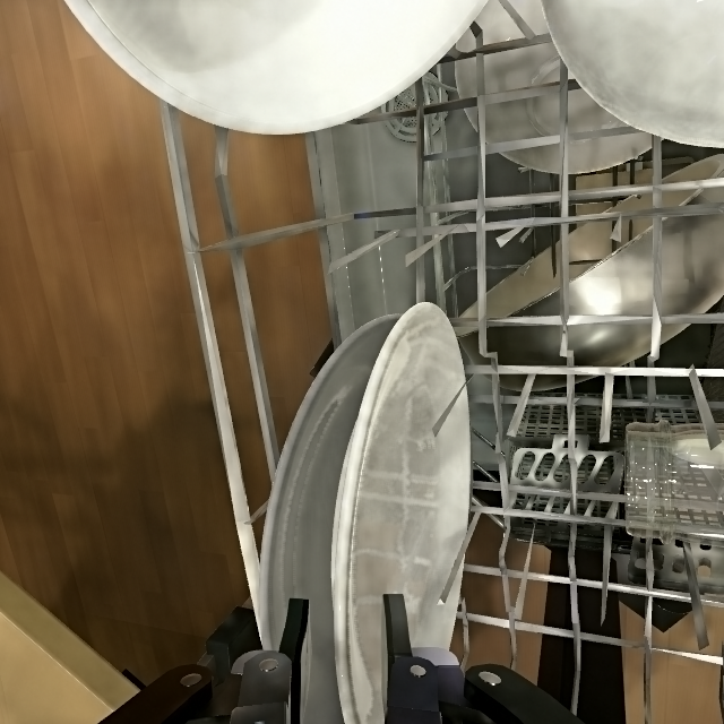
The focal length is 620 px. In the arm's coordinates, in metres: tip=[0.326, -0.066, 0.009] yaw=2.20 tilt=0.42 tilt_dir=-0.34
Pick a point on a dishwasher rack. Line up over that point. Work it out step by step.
Dishwasher rack: at (229, 448)
Where the gripper would land: (351, 614)
Gap right in the image: about -0.067 m
Gap up in the image: about 0.034 m
Image right, in the arm's axes = (cos(yaw), sin(yaw)) = (cos(2.20), sin(2.20)) = (-0.589, 0.808)
Image up, in the arm's axes = (-sin(yaw), cos(yaw)) = (-0.808, -0.589)
Move = gap right * image right + gap up * image up = -0.067 * (-0.589, 0.808) + 0.034 * (-0.808, -0.589) = (0.012, -0.074) m
Target = tip + move = (0.326, -0.066) + (0.012, -0.074) = (0.338, -0.140) m
Distance to move = sqrt(0.012^2 + (-0.074)^2) = 0.075 m
Lined up before the move (within 0.02 m)? 0.075 >= 0.02, so no
